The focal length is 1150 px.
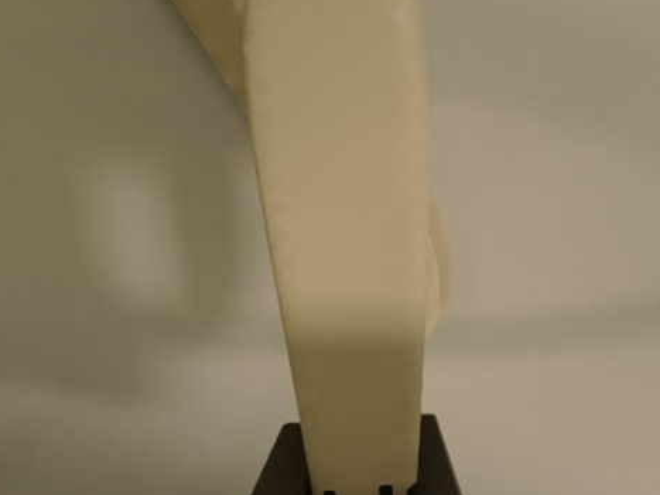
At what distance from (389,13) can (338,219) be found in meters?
0.019

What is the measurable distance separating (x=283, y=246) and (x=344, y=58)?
18mm

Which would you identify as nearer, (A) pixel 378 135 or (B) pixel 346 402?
(A) pixel 378 135

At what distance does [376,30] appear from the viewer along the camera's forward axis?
0.079 meters

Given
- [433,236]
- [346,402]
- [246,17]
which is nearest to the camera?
[246,17]

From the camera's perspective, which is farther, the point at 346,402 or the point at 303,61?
the point at 346,402

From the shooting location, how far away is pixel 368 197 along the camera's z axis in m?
0.088

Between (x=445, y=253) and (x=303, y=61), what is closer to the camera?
(x=303, y=61)

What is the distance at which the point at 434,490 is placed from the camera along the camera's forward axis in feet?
0.367

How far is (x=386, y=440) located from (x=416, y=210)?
0.093 ft

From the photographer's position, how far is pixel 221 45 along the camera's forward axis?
18.6 cm

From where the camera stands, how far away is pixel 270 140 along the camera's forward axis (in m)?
0.085

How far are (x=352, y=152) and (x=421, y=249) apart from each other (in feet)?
0.037

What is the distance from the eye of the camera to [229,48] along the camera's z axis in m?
0.187

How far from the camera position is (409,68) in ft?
0.264

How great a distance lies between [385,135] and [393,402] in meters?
0.030

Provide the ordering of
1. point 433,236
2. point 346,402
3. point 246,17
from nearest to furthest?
point 246,17 < point 346,402 < point 433,236

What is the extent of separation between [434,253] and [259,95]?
14.7 cm

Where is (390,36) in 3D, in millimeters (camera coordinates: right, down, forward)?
(4, -14, 79)

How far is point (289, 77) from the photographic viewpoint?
0.082 meters

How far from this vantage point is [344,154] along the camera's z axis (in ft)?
0.282

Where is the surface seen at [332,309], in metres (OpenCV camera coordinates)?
(0.000, 0.005, 0.097)

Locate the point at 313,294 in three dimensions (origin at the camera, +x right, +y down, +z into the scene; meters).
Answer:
(-0.001, 0.004, 0.096)
